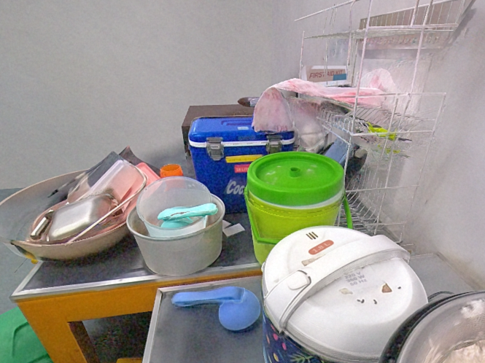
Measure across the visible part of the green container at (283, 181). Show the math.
Real span ≈ 21.2 cm
Edges: (246, 181), (344, 181)
Apparent span = 344 − 246 = 98 px
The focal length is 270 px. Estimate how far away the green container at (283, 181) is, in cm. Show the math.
Depth = focal length × real span / apparent span = 270 × 21.2 / 98 = 58.4 cm
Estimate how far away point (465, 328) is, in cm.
26.3
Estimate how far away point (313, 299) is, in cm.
36.9
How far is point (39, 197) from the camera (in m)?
0.92
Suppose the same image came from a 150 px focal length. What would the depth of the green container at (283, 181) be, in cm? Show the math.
Depth = focal length × real span / apparent span = 150 × 21.2 / 98 = 32.4 cm
